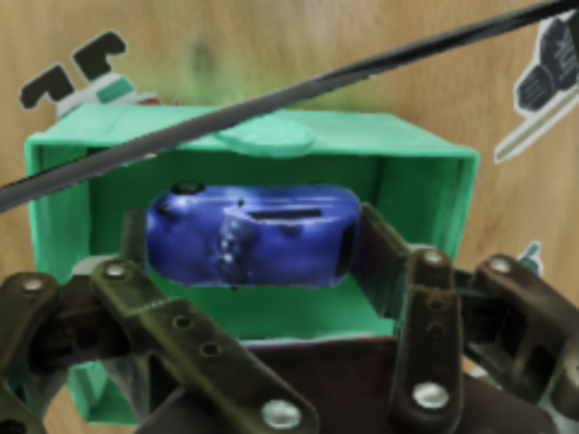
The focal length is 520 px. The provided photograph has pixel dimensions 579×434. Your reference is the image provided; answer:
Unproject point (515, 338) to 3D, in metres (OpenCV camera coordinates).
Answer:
(0.062, 0.033, 0.129)

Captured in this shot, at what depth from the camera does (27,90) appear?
7.03 inches

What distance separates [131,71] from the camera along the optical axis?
0.185 metres

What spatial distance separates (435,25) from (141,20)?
12.0 cm

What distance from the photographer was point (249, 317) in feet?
0.619

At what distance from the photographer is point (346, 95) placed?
20.6 cm

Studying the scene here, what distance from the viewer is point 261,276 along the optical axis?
152 millimetres

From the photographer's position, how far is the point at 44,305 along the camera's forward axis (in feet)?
0.318

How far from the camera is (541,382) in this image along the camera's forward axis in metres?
0.117

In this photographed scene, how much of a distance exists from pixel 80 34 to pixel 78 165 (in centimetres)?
16.3

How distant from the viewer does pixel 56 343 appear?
4.12 inches

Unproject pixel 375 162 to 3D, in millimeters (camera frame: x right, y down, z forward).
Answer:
(37, -22, 218)

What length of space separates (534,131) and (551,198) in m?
0.041

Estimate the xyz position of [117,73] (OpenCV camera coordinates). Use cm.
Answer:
(-6.5, -5.5, 18.4)

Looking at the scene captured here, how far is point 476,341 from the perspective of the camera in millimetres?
133
